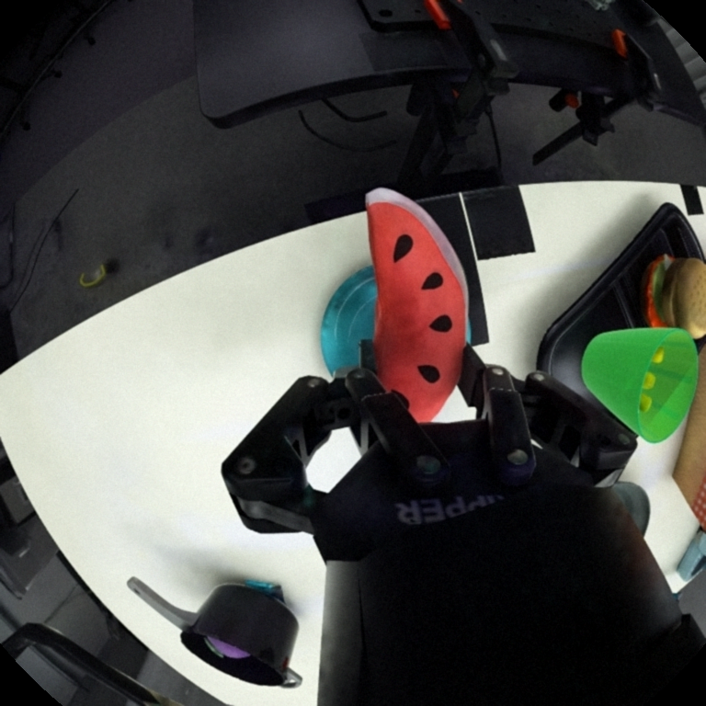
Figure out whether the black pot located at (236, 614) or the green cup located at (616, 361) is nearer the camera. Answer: The green cup.
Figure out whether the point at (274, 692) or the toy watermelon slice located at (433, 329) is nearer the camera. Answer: The toy watermelon slice located at (433, 329).
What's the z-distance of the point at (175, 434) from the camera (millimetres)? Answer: About 229 mm.
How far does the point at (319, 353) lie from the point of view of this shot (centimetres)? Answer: About 21.3 cm.
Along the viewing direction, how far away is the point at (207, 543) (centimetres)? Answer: About 25.3 cm.
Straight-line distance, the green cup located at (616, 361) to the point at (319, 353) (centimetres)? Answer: About 20.5 cm.
